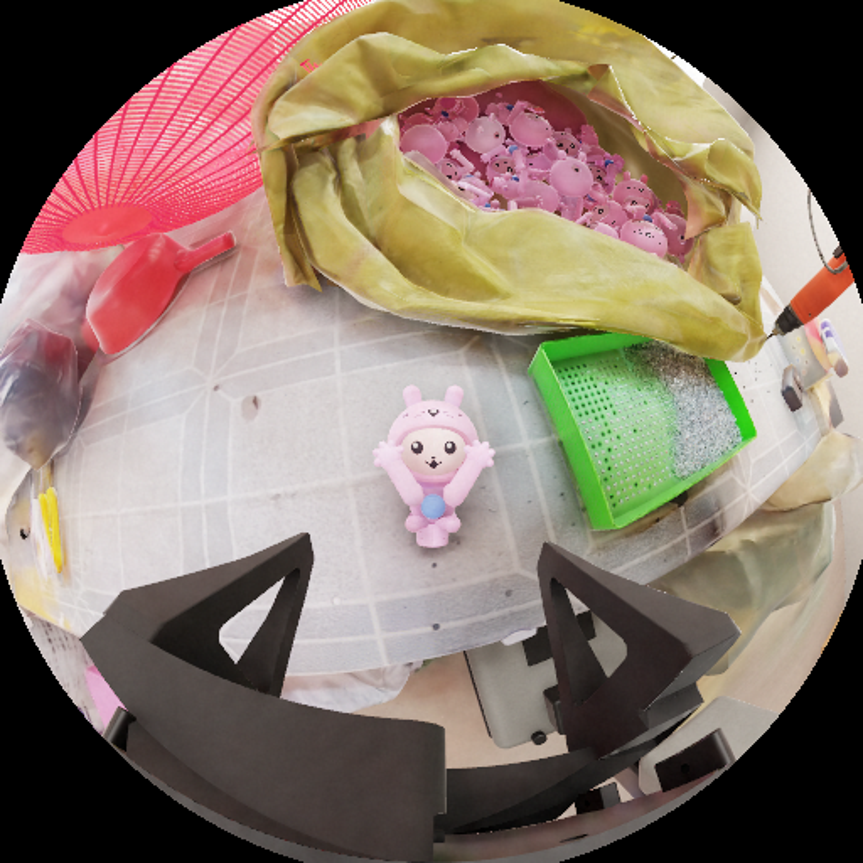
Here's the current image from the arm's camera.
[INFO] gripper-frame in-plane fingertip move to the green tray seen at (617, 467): Right by 15.1 cm; down by 1.9 cm.
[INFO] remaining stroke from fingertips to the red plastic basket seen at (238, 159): 18.9 cm.
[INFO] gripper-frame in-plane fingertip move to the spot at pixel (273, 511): Left by 12.0 cm; down by 4.8 cm.
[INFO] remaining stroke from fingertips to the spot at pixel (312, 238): 17.4 cm.
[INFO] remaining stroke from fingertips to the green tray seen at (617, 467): 10.9 cm.
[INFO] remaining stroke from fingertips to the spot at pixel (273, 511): 9.1 cm.
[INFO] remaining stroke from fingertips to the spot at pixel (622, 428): 13.0 cm.
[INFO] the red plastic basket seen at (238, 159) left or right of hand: Left.
